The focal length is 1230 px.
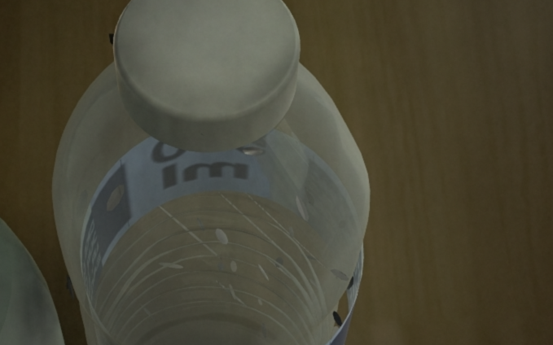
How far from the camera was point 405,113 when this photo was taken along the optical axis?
431 millimetres

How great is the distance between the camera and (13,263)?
0.902 ft

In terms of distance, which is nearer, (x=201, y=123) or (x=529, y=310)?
(x=201, y=123)

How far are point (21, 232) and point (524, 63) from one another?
0.187 meters

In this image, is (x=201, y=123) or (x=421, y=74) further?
(x=421, y=74)

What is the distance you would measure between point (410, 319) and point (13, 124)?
0.151m

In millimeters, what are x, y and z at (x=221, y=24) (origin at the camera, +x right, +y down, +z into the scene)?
(-9, -25, 204)

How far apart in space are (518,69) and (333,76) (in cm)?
6.7

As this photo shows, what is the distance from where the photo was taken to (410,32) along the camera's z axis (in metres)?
0.448

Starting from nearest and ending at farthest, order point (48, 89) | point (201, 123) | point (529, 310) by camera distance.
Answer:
point (201, 123)
point (529, 310)
point (48, 89)

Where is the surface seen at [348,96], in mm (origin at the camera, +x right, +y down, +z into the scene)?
(25, -27, 434)

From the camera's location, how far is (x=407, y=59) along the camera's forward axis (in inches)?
17.41

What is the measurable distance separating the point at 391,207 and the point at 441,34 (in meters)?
0.075

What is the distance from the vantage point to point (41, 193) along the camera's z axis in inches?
16.14

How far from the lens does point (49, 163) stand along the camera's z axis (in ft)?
1.363

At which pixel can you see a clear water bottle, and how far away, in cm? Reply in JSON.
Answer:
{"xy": [183, 203], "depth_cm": 21.3}

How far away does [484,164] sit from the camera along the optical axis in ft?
1.387

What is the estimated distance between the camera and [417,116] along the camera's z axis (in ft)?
1.414
